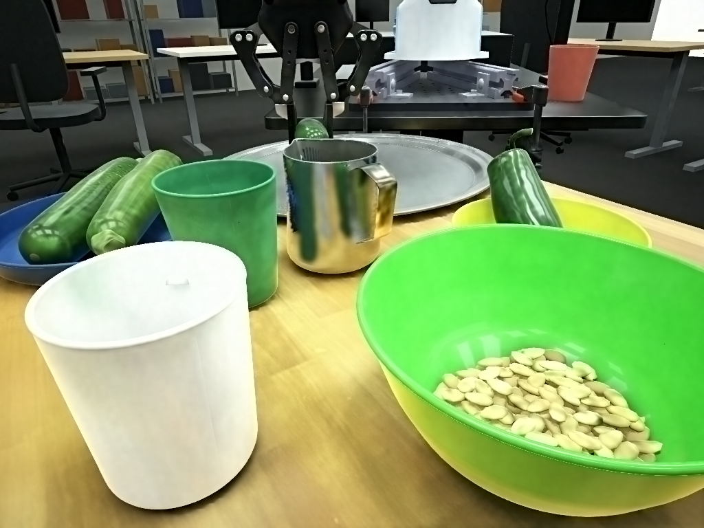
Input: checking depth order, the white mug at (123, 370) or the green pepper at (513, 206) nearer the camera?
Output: the white mug
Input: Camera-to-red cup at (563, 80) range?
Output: approx. 80.8 centimetres
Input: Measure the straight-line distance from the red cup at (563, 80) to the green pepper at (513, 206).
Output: approx. 61.9 centimetres
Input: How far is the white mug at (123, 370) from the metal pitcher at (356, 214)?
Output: approx. 21.1 centimetres
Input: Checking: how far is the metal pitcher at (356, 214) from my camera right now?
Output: approx. 33.0 centimetres
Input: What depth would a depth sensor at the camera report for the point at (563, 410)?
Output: approx. 20.4 centimetres
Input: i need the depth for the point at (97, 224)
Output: approx. 32.9 centimetres
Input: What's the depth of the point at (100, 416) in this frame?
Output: approx. 15.5 centimetres
